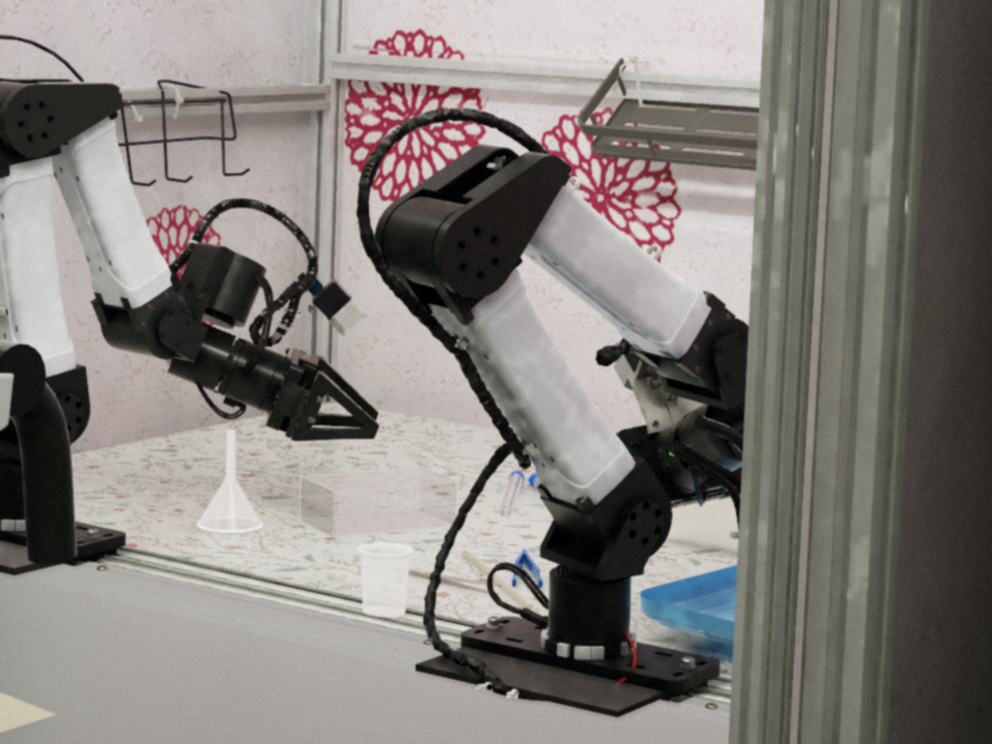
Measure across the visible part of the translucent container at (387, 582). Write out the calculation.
Real size ≈ 3.8 cm
Opposite edges: (361, 580), (407, 580)
Size in the image = 407 − 361 = 46 px
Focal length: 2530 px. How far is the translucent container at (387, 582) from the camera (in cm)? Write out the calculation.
Depth = focal length × real size / size in the image = 2530 × 3.8 / 46 = 209.0 cm
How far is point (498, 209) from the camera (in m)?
1.770
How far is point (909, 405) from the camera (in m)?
1.595
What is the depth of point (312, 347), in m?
3.058
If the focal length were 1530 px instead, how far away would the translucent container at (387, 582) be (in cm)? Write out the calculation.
Depth = focal length × real size / size in the image = 1530 × 3.8 / 46 = 126.4 cm
